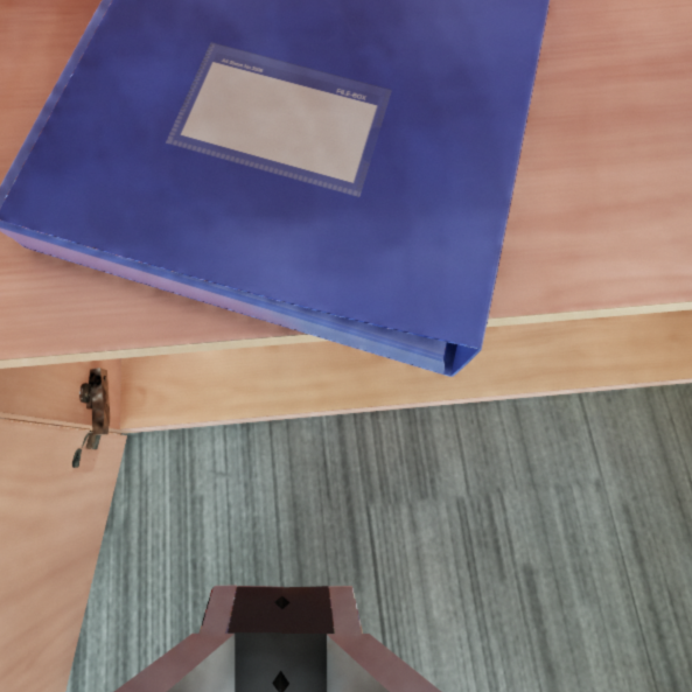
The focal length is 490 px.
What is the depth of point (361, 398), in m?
0.643
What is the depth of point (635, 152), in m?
0.285
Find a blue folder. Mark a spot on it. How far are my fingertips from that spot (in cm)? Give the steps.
Where the fingertips would meet: pixel (283, 614), depth ≈ 10.4 cm
Blue folder: pixel (312, 120), depth ≈ 24.3 cm
Ahead = object depth − fingertip depth = 24.3 − 10.4 = 13.9 cm
Right of the fingertips ≈ 1.1 cm
Down from the fingertips ≈ -15.8 cm
Distance = √(ahead² + right² + down²) = √(13.9² + 1.1² + (-15.8)²) = 21.1 cm
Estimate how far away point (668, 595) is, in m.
0.641
